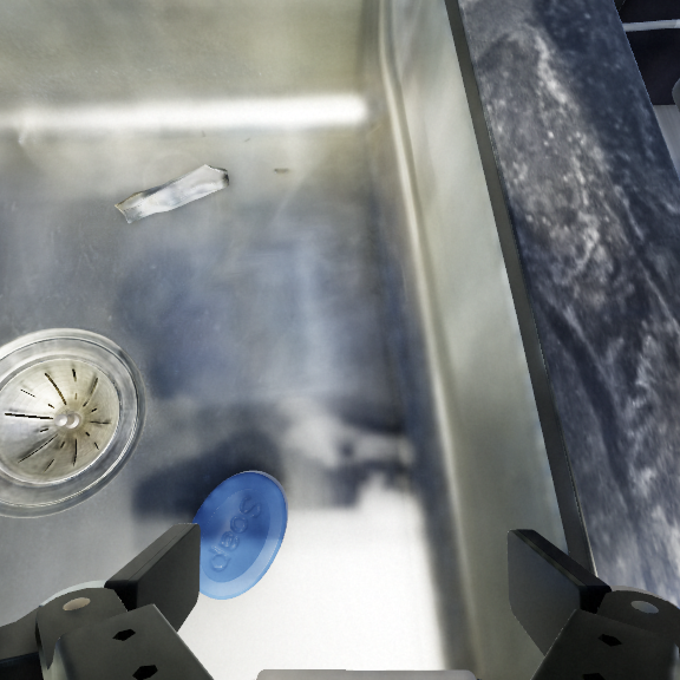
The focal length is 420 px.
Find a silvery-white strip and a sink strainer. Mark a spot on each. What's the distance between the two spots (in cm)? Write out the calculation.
Silvery-white strip: at (141, 206), depth: about 33.1 cm
Sink strainer: at (38, 414), depth: about 31.2 cm
Difference across the image: about 17.6 cm
Depth difference = 33.1 - 31.2 = 1.9 cm
Straight-line distance = sqrt(difference across the image^2 + depth difference^2) = sqrt(17.6^2 + 1.9^2) = 17.7 cm
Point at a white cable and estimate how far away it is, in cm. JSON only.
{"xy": [626, 26], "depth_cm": 53.7}
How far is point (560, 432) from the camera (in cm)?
16.0
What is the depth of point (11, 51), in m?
0.301
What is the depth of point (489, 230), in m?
0.204
